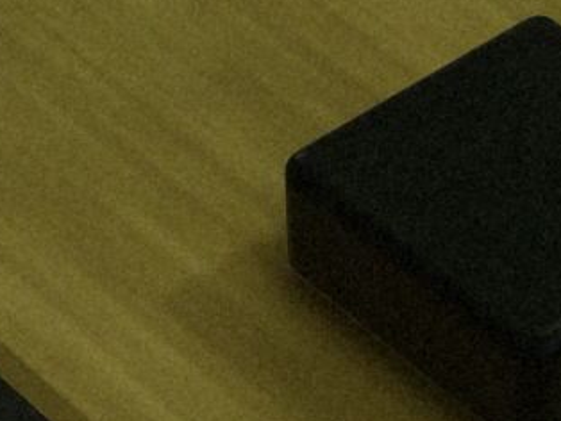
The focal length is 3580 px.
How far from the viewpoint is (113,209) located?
1.19 metres

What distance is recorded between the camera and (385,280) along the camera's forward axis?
110.9 centimetres

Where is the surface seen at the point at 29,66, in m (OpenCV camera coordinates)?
(-0.087, -0.050, 1.241)

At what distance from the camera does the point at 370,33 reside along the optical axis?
1251 millimetres

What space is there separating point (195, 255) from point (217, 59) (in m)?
0.10

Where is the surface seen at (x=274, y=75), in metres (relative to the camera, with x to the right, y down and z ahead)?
(-0.002, -0.046, 1.235)

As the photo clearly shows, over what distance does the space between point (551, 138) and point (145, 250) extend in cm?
14.1

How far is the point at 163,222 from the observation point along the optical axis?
1181 mm

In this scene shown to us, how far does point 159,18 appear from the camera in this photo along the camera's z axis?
1259 millimetres

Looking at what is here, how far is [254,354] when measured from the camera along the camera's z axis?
1.14 m

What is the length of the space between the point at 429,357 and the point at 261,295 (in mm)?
72

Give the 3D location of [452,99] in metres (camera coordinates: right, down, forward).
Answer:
(0.055, -0.036, 1.144)

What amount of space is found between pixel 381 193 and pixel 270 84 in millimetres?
130

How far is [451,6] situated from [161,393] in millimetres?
213

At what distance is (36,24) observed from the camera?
1258mm

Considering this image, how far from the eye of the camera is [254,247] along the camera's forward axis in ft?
3.84

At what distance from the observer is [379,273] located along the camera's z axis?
1.11 meters
